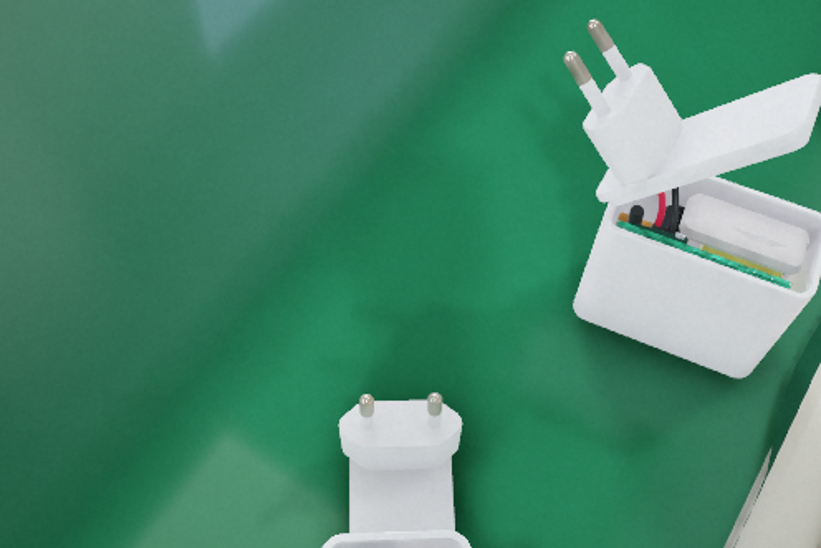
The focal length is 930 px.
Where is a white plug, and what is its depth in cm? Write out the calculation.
Position in the image: (384, 461)
Edge pixels: (349, 464), (451, 461)
Size in pixels = √((451 - 349)² + (464 - 461)²) = 102 px
Actual size ≈ 3.0 cm
Distance from the camera = focal length · actual size / size in pixels = 930 · 3.0 / 102 = 27.4 cm
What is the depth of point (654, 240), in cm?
25.7
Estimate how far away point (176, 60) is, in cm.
36.6
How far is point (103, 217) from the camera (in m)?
0.33
